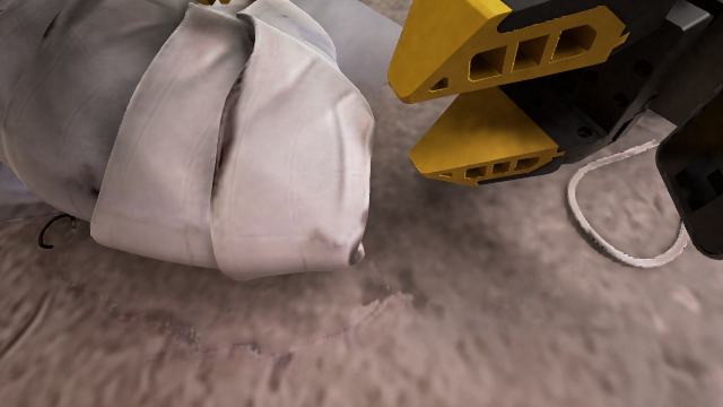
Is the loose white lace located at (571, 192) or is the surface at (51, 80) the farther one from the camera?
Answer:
loose white lace located at (571, 192)
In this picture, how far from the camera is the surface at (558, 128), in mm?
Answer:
139
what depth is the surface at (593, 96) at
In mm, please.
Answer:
130
